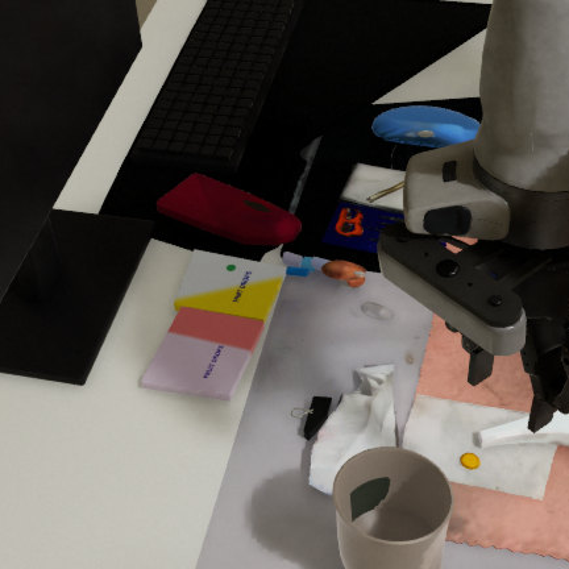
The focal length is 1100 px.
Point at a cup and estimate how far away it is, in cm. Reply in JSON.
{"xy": [398, 514], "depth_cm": 93.6}
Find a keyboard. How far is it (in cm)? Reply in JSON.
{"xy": [240, 57], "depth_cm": 143.4}
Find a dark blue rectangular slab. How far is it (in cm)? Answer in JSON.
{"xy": [340, 241], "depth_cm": 120.6}
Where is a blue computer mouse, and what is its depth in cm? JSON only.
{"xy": [448, 121], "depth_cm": 132.0}
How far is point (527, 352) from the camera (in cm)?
78.4
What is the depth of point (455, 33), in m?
1.478
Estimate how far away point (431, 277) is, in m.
0.710
